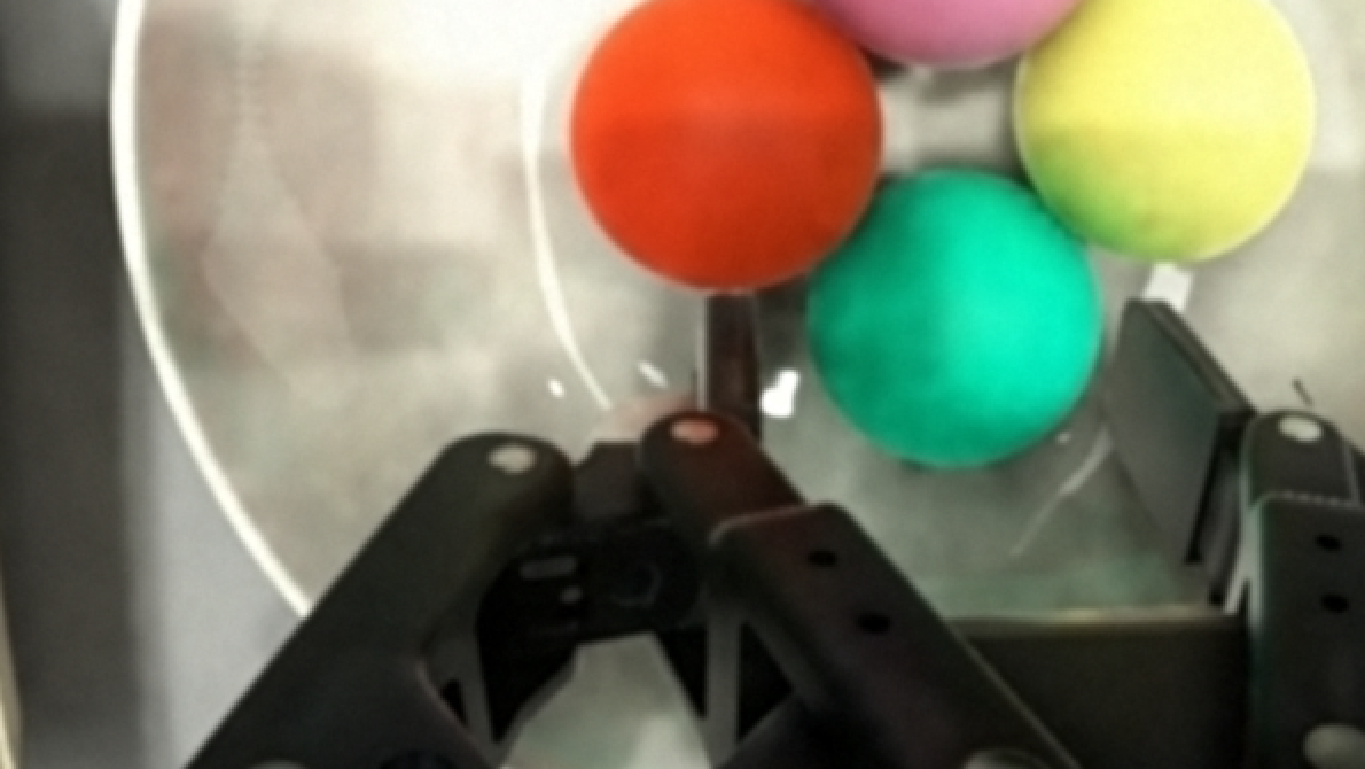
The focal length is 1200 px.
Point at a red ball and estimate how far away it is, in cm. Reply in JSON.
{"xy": [700, 171], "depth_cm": 13.2}
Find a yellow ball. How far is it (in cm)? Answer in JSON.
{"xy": [1168, 58], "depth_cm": 12.9}
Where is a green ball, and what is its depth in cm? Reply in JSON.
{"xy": [955, 283], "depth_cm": 14.1}
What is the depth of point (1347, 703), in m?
0.075
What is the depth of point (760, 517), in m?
0.100
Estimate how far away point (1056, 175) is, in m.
0.142
